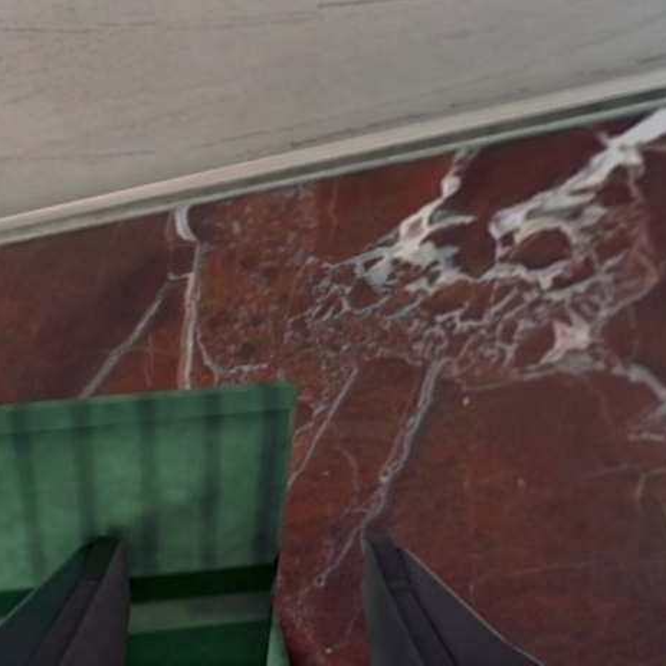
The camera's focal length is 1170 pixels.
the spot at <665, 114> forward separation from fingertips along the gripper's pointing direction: 32.7 cm
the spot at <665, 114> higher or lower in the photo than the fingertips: higher
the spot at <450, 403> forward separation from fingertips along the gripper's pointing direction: 23.1 cm
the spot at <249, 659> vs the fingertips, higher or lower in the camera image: lower
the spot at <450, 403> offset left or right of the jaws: 9.3 cm to the right
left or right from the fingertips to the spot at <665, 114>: right
